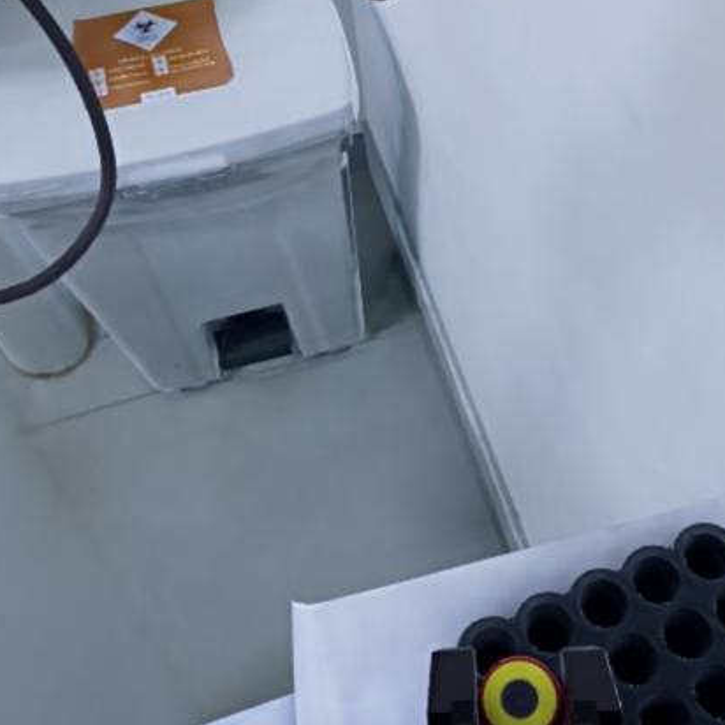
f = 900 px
(1) Give me the range from the camera to pixel <44, 134>. I need it in cm.
Solution: 89 centimeters
(2) Give me the range from the camera to pixel <344, 504>. I need it in cm.
Solution: 117 centimeters
(3) Give me the range from the camera to the red-capped tube at pixel <516, 688>. I need it in cm.
Solution: 16 centimeters
(4) Give me the range from the camera to pixel <199, 483>. I need it in cm.
Solution: 122 centimeters
(5) Give me the range from the camera to pixel <241, 479>. I need it in cm.
Solution: 121 centimeters
